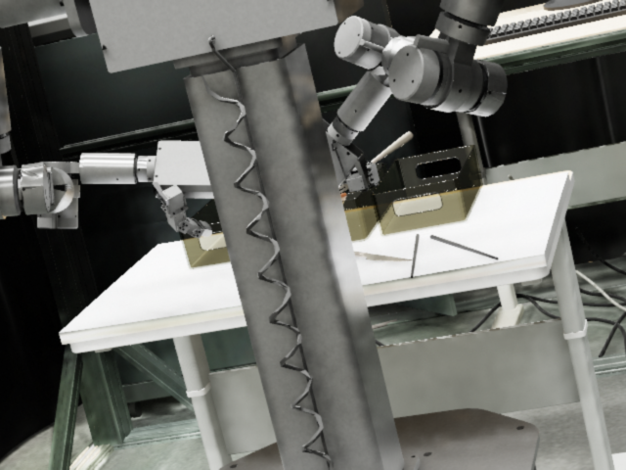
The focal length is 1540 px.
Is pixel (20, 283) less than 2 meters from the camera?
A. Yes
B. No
B
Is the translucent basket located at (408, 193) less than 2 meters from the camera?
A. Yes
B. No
B
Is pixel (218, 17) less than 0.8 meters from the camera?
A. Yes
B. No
B
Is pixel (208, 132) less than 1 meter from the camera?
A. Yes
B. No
B
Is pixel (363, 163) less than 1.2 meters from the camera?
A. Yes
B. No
B
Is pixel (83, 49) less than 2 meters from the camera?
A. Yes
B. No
B
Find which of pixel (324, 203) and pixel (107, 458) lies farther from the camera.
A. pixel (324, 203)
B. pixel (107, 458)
B
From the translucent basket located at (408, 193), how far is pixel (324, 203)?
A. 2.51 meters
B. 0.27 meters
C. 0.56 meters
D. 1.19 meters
C
